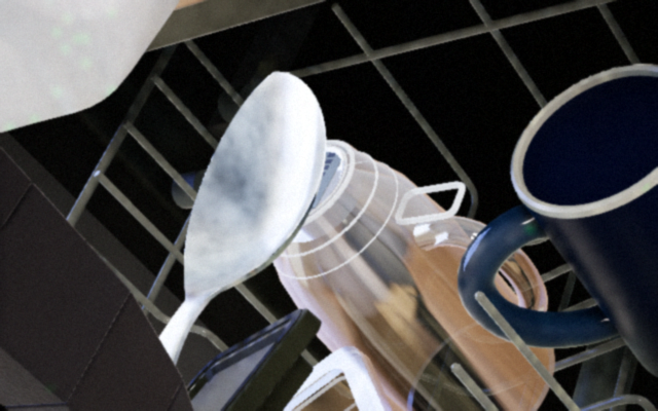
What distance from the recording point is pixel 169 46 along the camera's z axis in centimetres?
62.9

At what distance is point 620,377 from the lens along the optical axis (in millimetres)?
530

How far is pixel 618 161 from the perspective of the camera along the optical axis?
1.479ft

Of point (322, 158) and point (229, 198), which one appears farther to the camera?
point (229, 198)

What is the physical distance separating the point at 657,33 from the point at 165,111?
2.047 ft

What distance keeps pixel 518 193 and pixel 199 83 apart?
0.921ft

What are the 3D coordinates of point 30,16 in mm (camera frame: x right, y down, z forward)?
(-28, -18, 122)

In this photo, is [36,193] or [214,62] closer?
[36,193]

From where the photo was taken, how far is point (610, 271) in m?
0.458

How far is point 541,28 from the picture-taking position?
39.13 inches

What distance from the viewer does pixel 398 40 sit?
0.845 m

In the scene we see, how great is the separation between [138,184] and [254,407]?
21.5 cm

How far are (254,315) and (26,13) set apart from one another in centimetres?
60.5

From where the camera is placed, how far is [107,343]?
0.705ft

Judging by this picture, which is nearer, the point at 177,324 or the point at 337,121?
the point at 177,324

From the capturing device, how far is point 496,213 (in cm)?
91.2

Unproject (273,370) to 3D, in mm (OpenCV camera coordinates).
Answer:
(-21, 63, 490)
